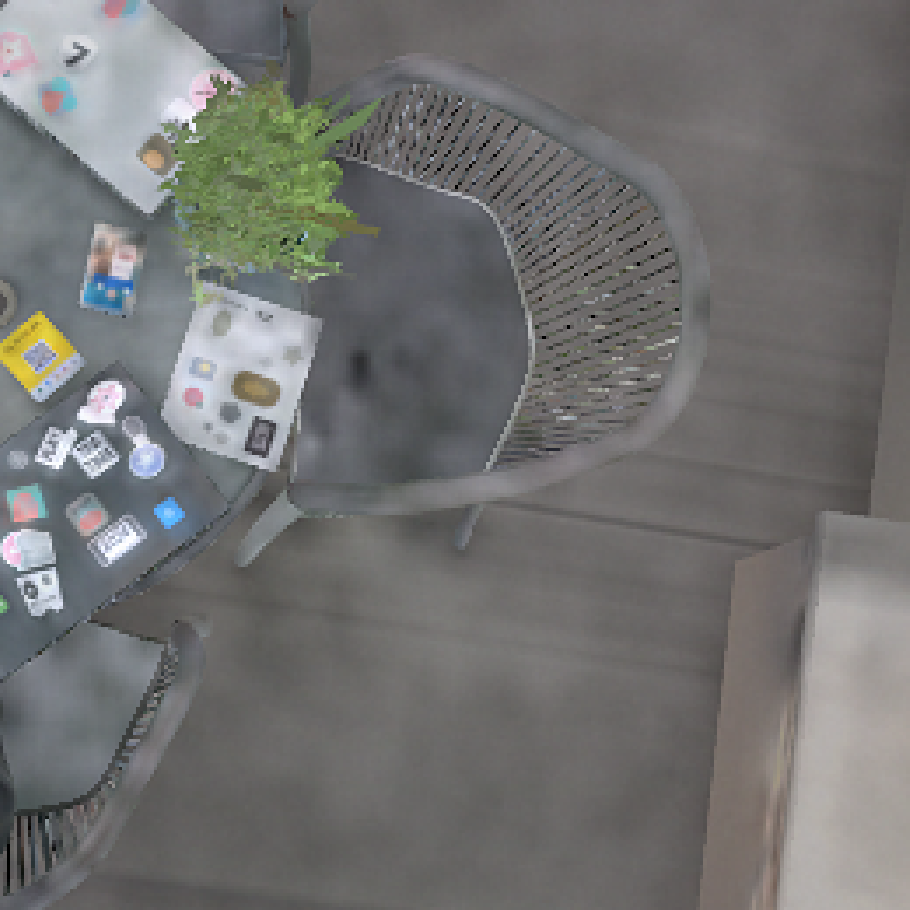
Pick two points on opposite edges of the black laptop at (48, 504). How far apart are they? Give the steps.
Actual size ≈ 23.5 cm
Edges: (3, 444), (115, 594)
Size in the image = √((115 - 3)² + (594 - 444)²) = 187 px
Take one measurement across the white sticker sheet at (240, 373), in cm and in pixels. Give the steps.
Actual size ≈ 21.4 cm
Edges: (214, 454), (265, 301)
Size in the image = √((265 - 214)² + (454 - 301)²) = 161 px
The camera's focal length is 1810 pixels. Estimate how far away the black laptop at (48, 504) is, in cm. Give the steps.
Depth = focal length · actual size / size in the image = 1810 · 23.5 / 187 = 227.5 cm
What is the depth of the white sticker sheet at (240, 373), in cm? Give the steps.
Depth = focal length · actual size / size in the image = 1810 · 21.4 / 161 = 240.6 cm
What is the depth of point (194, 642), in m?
2.35
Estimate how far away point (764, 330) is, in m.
3.21
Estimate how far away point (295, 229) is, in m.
2.16
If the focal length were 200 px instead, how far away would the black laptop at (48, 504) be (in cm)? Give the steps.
Depth = focal length · actual size / size in the image = 200 · 23.5 / 187 = 25.1 cm
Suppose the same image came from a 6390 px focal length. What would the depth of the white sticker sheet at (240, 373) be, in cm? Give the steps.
Depth = focal length · actual size / size in the image = 6390 · 21.4 / 161 = 849.4 cm
